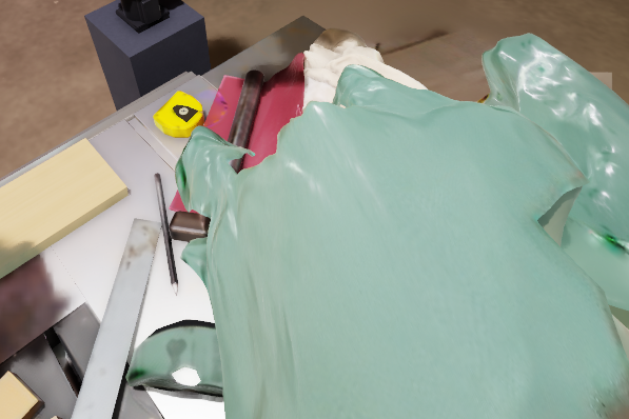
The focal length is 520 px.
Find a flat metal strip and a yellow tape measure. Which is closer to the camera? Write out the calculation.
Flat metal strip: pixel (111, 336), depth ≈ 49.8 cm
Yellow tape measure: pixel (184, 108), depth ≈ 67.1 cm
Comparison: 49.8 < 67.1
Answer: flat metal strip
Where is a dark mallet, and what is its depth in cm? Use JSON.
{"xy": [246, 100], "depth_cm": 67.1}
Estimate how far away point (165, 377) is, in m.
0.48
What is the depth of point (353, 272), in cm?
31.2
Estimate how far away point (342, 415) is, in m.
0.32
